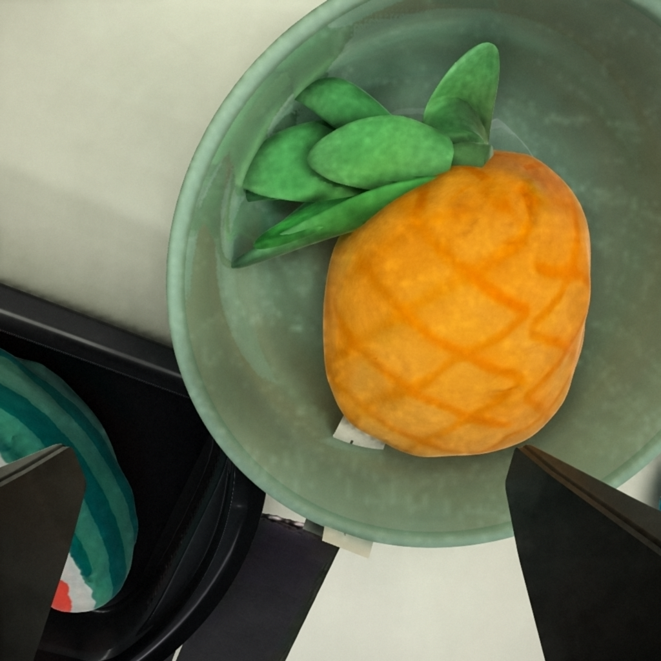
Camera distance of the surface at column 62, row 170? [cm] 26.0
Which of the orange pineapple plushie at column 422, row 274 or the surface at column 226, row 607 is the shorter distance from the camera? orange pineapple plushie at column 422, row 274
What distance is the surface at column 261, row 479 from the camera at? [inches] 8.5
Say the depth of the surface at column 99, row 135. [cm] 25.8
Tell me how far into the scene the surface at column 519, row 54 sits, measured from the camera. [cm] 22.7
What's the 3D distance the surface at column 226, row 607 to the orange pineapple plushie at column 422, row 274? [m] 0.206
